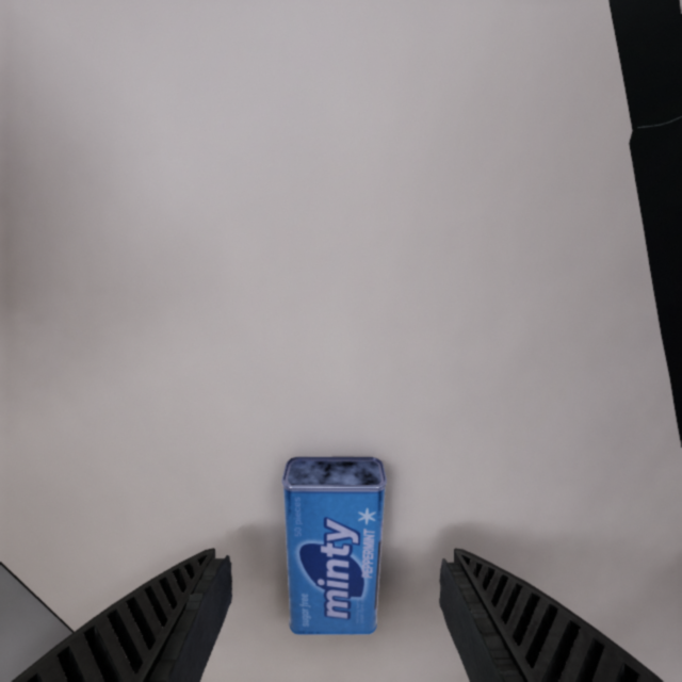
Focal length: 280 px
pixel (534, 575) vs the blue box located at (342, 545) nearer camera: blue box located at (342, 545)
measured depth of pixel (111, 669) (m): 0.066
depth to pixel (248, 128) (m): 0.087
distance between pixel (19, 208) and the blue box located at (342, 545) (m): 0.164
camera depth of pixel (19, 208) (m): 0.092
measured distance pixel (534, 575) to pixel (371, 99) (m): 0.214
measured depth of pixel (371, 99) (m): 0.085
